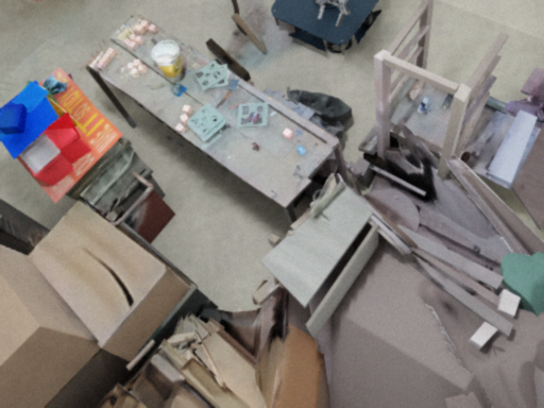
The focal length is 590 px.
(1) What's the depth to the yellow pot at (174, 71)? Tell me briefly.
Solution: About 9.2 feet from the camera.
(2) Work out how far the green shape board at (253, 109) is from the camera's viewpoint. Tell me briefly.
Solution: Around 8.8 feet.
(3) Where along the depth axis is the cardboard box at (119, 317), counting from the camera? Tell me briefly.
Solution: Close to 7.8 feet.
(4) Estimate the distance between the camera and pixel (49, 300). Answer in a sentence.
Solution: The depth is 7.6 feet.
